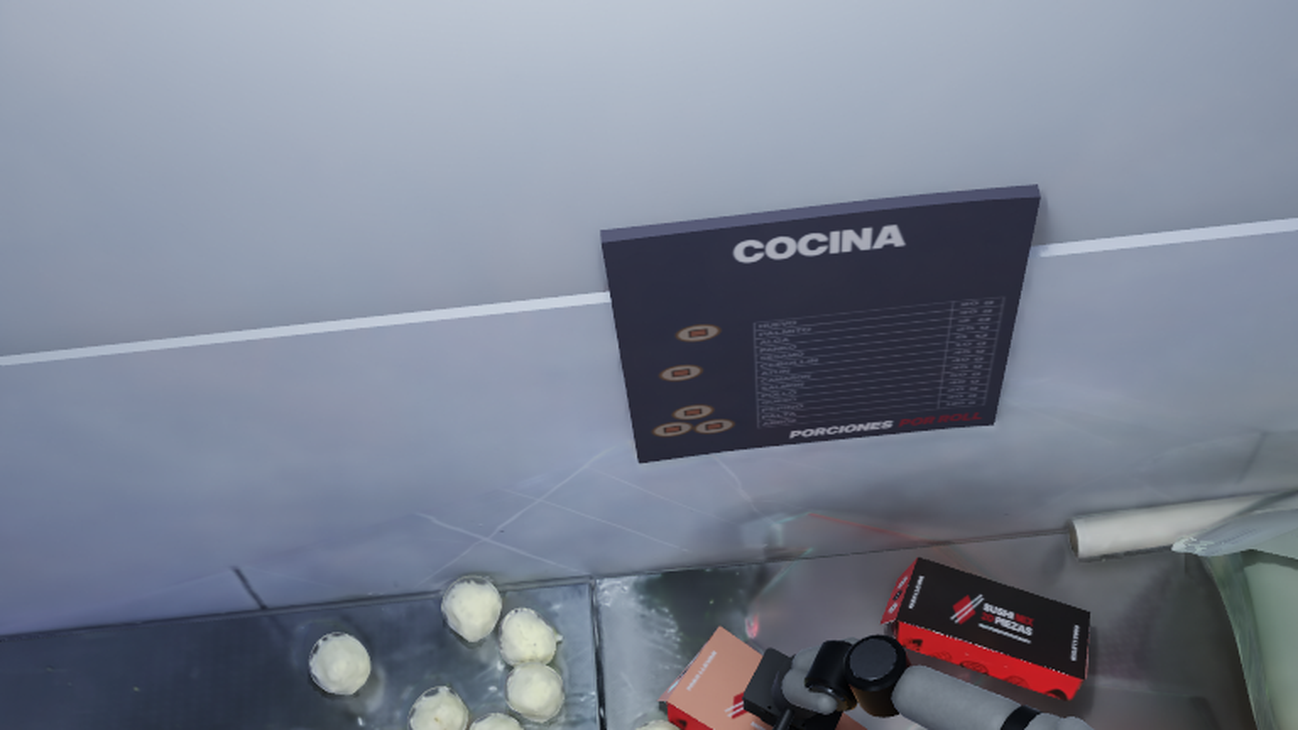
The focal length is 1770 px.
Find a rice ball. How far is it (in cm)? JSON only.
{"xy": [479, 595], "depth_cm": 210.7}
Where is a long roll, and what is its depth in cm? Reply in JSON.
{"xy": [1133, 526], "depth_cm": 210.4}
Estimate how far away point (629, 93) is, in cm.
139.5
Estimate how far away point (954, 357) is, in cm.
176.5
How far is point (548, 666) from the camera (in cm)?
207.4
